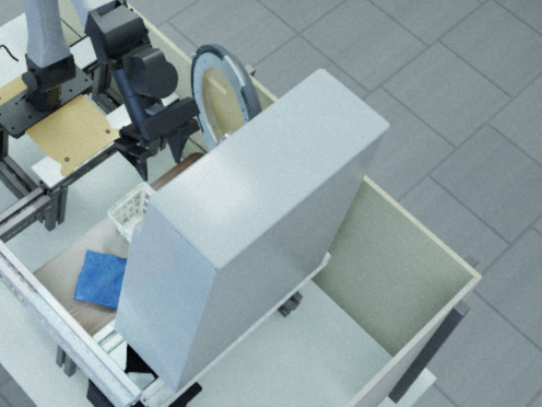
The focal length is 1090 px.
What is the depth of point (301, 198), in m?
1.53
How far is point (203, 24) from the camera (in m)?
3.52
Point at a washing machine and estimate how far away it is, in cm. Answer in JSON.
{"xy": [289, 163], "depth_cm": 157.0}
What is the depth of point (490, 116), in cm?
339.8
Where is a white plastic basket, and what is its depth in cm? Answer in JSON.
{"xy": [128, 224], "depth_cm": 202.9}
